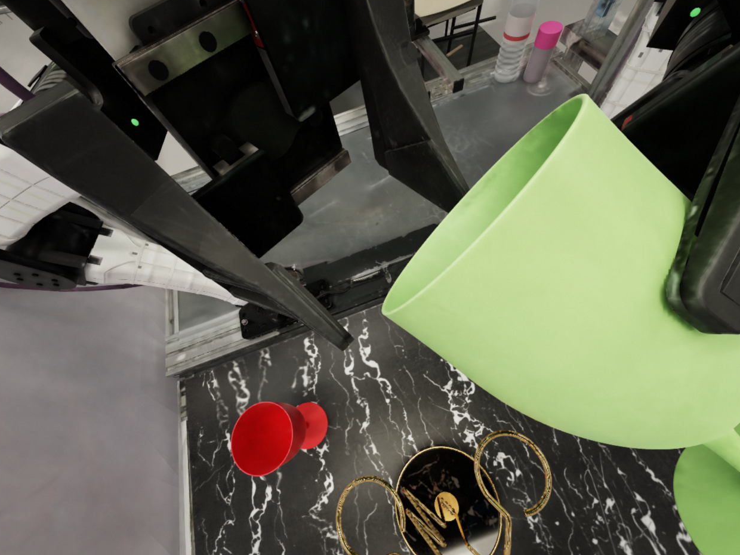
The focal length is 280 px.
**Between the water bottle @ <529, 1> and the pink capped container @ <549, 29>, what's the distance? (in meters)**
about 0.088 m

**Between the red wine glass @ <254, 444> and the gold wine glass rack @ <457, 526>, what's the distance? (in meters)**
about 0.319 m

**Between the spot at <153, 249> and the spot at <209, 120>, what's the distance? (in meters)**
about 0.339 m

**Between the spot at <394, 274> and the spot at <693, 82>, what's the distance? (in meters)**
about 0.524 m

**Between the spot at <233, 515> and the spot at <429, 292>, what's the distance? (in meters)**
about 0.619 m

